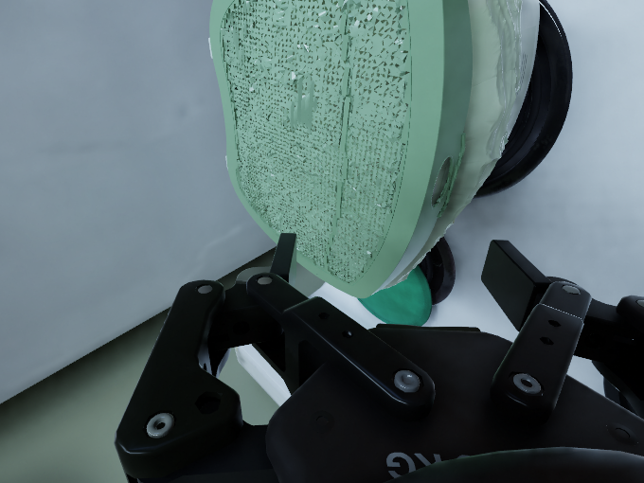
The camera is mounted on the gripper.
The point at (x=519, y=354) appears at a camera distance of 3in.
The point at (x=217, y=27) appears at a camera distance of 11in.
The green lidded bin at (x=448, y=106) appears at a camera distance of 8in.
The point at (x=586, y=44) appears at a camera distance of 13in.
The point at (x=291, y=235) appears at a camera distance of 6in.
